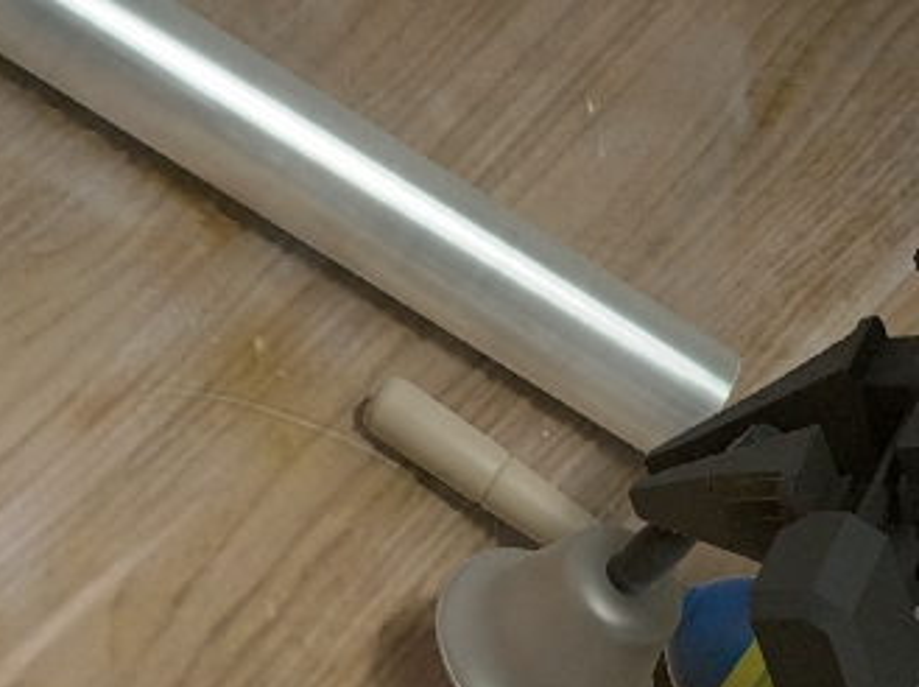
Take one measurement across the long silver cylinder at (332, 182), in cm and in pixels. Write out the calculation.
True span: about 4.3 cm
Edge pixels: (299, 238), (370, 122)
Span in the image = sqrt((370 - 299)^2 + (238 - 122)^2) = 136 px
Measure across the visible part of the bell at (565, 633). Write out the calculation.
True span: about 6.9 cm
Edge pixels: (439, 597), (656, 660)
Span in the image = sqrt((656 - 439)^2 + (660 - 597)^2) = 226 px
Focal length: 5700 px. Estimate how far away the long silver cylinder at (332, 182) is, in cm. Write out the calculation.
Depth = focal length * true span / span in the image = 5700 * 4.3 / 136 = 180.2 cm
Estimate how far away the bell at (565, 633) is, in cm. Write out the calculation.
Depth = focal length * true span / span in the image = 5700 * 6.9 / 226 = 174.0 cm
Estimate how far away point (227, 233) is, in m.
1.801
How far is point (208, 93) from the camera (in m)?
1.774
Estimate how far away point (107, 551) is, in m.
1.705
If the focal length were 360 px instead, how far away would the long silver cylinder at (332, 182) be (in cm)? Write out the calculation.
Depth = focal length * true span / span in the image = 360 * 4.3 / 136 = 11.4 cm
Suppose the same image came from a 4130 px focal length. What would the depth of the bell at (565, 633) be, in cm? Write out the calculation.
Depth = focal length * true span / span in the image = 4130 * 6.9 / 226 = 126.1 cm
